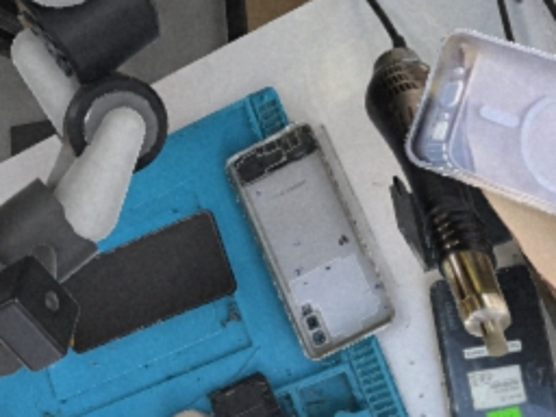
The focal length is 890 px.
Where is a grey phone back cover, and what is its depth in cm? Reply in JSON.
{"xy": [311, 205], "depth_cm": 66.9}
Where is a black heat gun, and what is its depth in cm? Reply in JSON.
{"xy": [392, 96], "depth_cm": 56.0}
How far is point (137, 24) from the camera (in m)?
0.49
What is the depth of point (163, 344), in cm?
69.8
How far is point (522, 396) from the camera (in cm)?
61.0
